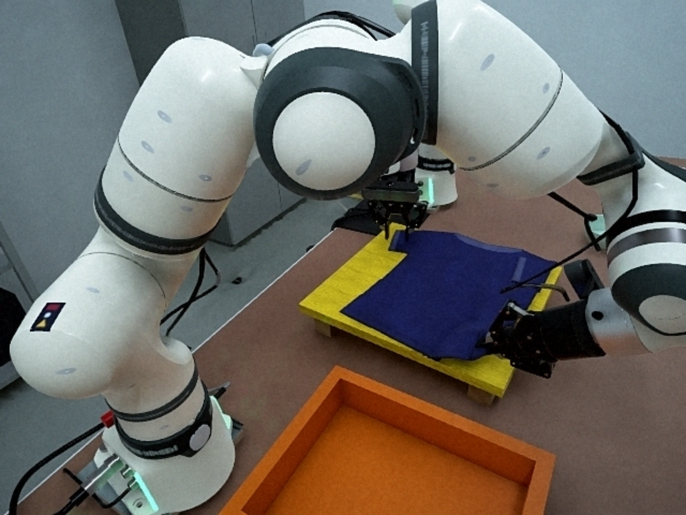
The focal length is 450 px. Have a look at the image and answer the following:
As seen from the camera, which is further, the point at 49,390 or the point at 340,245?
the point at 340,245

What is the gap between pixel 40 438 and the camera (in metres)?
1.63

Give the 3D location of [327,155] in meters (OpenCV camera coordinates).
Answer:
(-0.010, -0.067, 0.293)

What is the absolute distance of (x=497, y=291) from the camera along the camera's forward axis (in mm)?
902

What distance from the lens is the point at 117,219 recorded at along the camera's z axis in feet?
1.28

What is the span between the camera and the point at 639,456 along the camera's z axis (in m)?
0.69

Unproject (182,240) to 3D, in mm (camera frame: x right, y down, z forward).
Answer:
(-147, -15, 412)

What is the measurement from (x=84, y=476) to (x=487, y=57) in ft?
2.55

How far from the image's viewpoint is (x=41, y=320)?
40.0 centimetres

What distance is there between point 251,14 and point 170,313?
211.9 centimetres

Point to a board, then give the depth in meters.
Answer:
[375, 258], 1.039 meters

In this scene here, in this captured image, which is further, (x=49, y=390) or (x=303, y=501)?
(x=303, y=501)

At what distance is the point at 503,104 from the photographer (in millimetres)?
330

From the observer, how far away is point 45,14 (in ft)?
6.28

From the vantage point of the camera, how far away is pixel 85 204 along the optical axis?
2.26 m

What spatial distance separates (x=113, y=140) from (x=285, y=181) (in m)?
2.35
